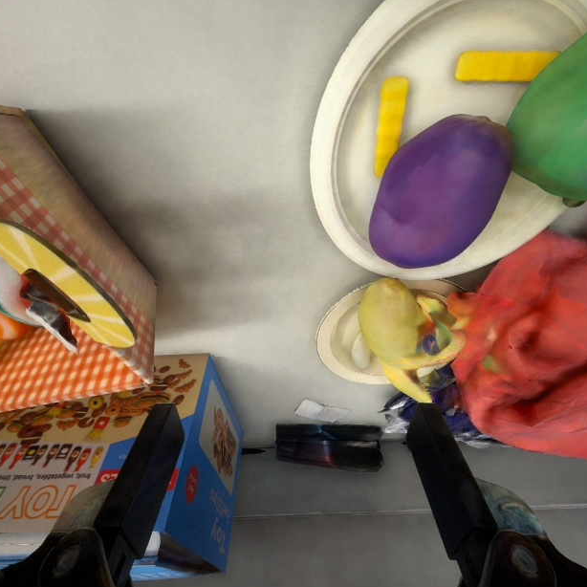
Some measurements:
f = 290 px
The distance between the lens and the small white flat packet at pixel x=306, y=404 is 40.3 centimetres.
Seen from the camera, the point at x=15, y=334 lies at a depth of 25.0 centimetres.
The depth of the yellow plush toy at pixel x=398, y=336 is 22.0 centimetres.
